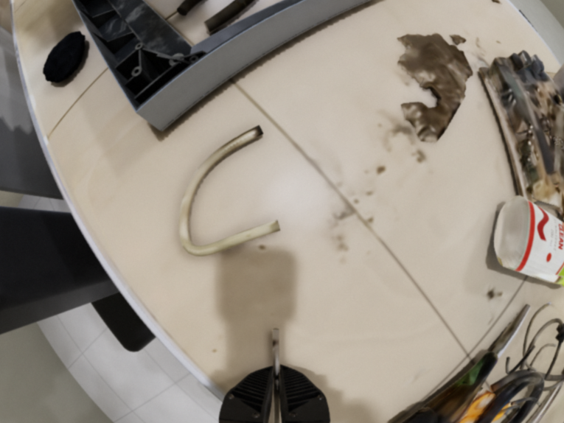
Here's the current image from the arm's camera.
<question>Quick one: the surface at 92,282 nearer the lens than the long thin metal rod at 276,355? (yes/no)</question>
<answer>No</answer>
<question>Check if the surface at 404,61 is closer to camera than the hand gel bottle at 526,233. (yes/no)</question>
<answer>No</answer>
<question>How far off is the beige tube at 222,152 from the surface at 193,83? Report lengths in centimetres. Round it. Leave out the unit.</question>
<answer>5</answer>
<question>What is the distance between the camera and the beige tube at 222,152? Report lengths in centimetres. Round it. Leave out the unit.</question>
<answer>16</answer>
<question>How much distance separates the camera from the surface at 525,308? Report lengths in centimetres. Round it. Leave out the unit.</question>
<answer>16</answer>
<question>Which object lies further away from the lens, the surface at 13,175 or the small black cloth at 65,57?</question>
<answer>surface at 13,175</answer>
